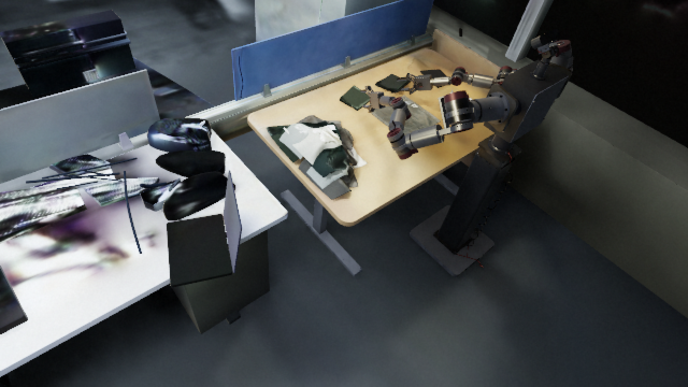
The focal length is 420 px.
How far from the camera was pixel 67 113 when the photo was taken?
167.7 cm

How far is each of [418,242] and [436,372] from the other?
82.1 centimetres

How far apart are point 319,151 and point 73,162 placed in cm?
106.8

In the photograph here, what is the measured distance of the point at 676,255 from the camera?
2.495m

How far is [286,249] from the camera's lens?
102.62 inches

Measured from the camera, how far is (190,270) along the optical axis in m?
1.547

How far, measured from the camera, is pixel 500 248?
2805 mm

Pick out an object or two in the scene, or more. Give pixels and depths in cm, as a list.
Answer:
- heaped white towel (319, 139): 198.3 cm
- heaped dark towel (324, 168): 195.8 cm
- folded dark green towel (387, 84): 260.2 cm

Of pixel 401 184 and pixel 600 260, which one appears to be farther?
pixel 600 260

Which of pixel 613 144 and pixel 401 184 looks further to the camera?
pixel 613 144

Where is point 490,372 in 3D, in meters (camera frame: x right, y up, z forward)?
(0.791, -0.965, 2.240)

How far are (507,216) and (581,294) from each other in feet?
2.224

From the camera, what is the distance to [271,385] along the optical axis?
2072 millimetres

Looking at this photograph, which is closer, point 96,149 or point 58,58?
point 96,149

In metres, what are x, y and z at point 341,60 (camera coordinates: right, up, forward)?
(-0.016, 0.814, 2.549)

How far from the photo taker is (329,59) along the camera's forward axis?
8.113 feet

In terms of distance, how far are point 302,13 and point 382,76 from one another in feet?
3.563

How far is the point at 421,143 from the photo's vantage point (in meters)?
1.820
